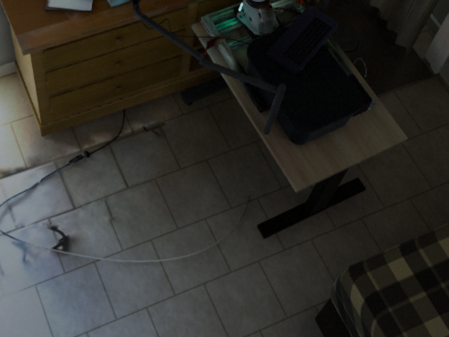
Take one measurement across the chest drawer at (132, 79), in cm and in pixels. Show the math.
Actual size ≈ 75.1 cm
Endpoints: (50, 107), (181, 64)
Size in the image = sqrt((181 - 50)^2 + (107 - 64)^2) = 138 px
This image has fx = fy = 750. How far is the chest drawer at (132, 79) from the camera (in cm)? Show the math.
Depth = focal length * actual size / size in the image = 750 * 75.1 / 138 = 408.2 cm
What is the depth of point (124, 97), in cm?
419.4
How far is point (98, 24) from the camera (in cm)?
354.7
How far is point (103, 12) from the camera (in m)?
3.588
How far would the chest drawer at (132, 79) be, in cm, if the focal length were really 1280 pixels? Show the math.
Depth = focal length * actual size / size in the image = 1280 * 75.1 / 138 = 696.6 cm
